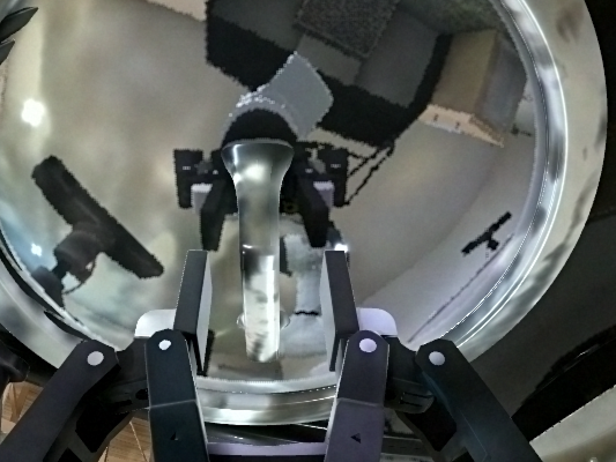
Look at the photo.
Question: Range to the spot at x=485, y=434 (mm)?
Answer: 91 millimeters

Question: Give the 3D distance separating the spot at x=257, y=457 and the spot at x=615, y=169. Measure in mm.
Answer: 224 millimeters

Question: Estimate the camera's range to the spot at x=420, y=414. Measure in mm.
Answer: 120 millimeters

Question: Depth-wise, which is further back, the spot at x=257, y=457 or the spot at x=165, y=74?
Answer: The spot at x=165, y=74

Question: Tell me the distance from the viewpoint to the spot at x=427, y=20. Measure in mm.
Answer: 126 millimeters

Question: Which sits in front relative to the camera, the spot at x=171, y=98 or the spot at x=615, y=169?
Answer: The spot at x=171, y=98

